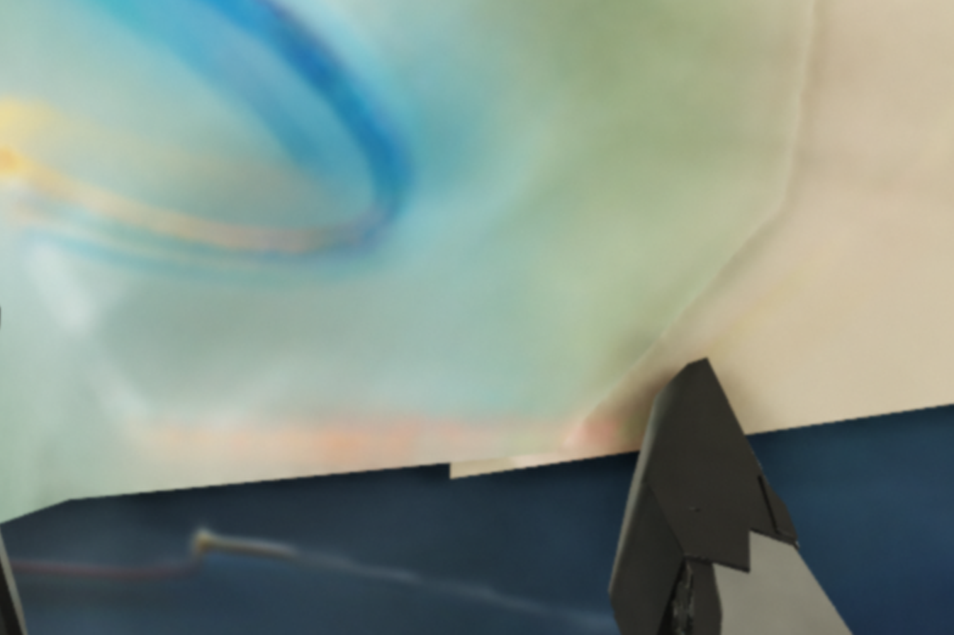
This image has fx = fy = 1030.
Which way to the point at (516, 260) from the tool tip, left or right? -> Right
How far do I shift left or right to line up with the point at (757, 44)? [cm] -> 5.0 centimeters right
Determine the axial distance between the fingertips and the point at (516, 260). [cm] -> Approx. 0.6 centimeters
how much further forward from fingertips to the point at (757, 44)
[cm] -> Approx. 1.5 centimeters
